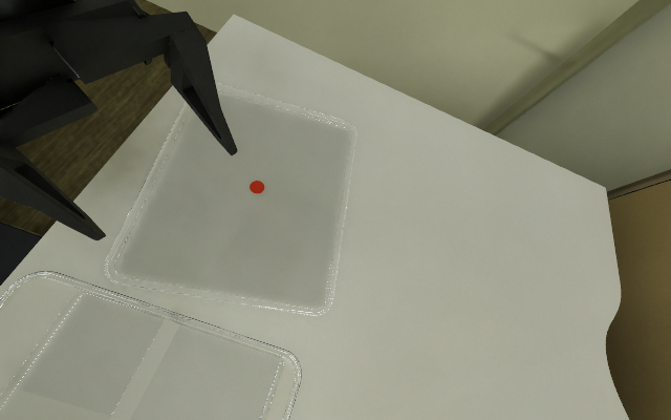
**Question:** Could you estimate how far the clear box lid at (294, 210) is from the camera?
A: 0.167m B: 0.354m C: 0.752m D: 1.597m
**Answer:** B: 0.354m

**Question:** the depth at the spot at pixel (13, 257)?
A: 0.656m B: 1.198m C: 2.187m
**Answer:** A: 0.656m

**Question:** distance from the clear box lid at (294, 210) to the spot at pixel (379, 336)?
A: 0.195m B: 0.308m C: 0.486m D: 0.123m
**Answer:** A: 0.195m

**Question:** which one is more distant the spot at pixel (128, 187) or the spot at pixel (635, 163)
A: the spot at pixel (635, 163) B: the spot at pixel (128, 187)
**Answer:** A: the spot at pixel (635, 163)

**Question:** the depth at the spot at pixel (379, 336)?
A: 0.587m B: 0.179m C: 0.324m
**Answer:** C: 0.324m

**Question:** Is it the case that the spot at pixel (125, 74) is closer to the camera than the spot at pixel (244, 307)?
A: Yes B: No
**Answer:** B: No

